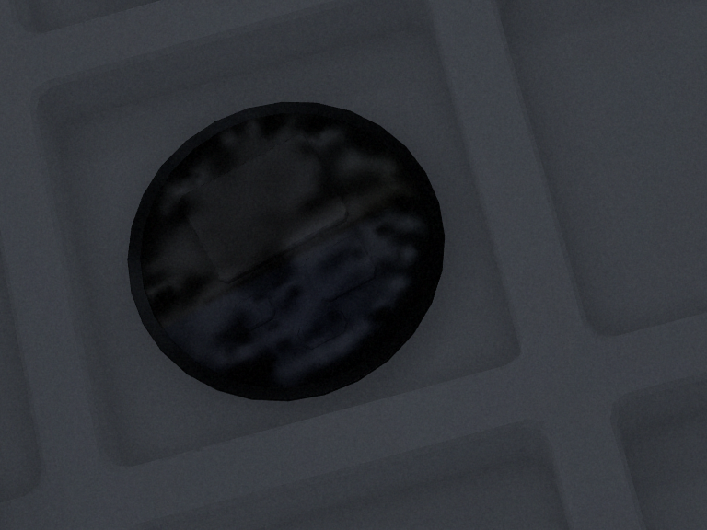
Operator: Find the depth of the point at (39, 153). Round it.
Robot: 38 cm
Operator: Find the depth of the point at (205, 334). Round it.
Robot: 37 cm
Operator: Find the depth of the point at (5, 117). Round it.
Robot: 38 cm
